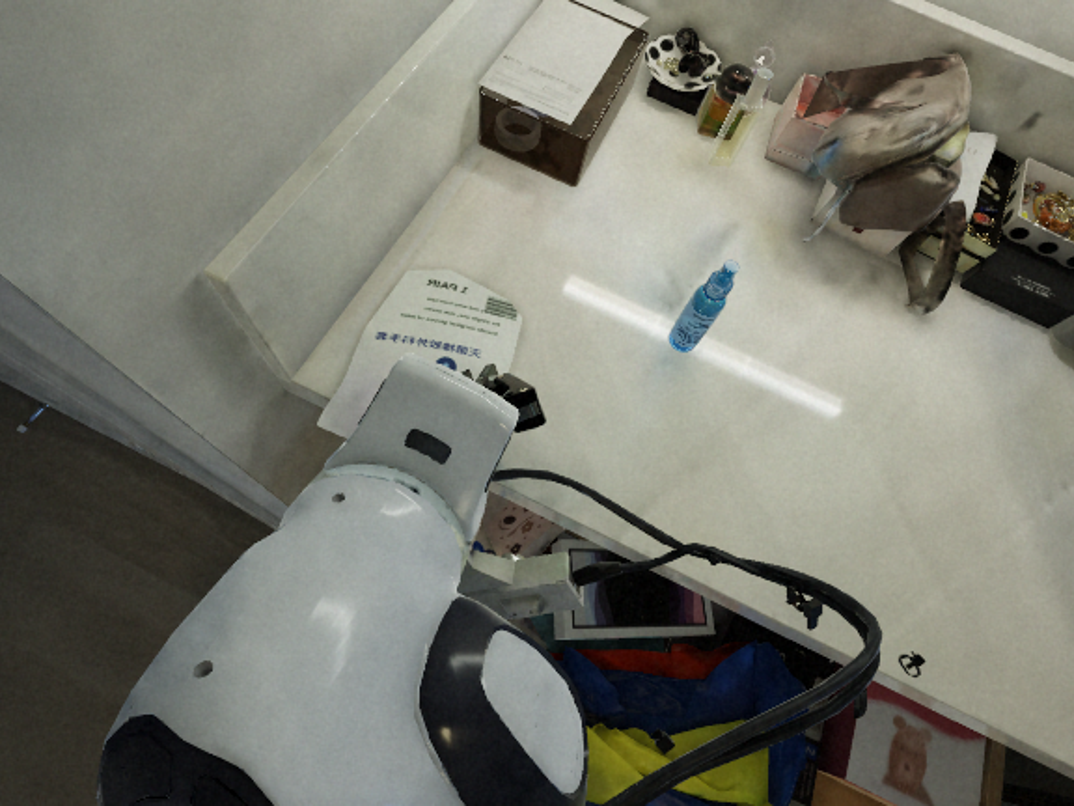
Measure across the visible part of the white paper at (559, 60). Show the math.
Real size: about 10.8 cm
Opposite edges: (518, 33), (596, 84)
Size in the image = sqrt((596 - 518)^2 + (84 - 33)^2) = 93 px
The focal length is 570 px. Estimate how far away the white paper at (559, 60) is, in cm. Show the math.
Distance from the camera = focal length * real size / size in the image = 570 * 10.8 / 93 = 66.2 cm
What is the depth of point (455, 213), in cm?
62.0
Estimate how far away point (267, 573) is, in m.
0.199
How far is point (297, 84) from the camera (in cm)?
38.8
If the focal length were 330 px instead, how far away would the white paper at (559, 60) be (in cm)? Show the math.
Distance from the camera = focal length * real size / size in the image = 330 * 10.8 / 93 = 38.3 cm
